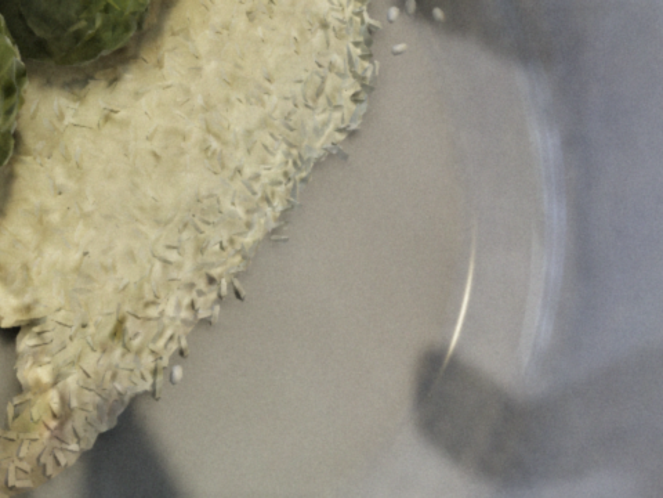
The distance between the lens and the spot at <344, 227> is 21.0 cm.
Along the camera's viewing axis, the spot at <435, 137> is 22.4 cm out.
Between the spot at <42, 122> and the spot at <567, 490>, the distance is 11.6 cm.
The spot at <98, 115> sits 18.1 cm from the camera.
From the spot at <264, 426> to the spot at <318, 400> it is 1.3 cm.
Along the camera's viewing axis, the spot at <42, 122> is 17.5 cm out.
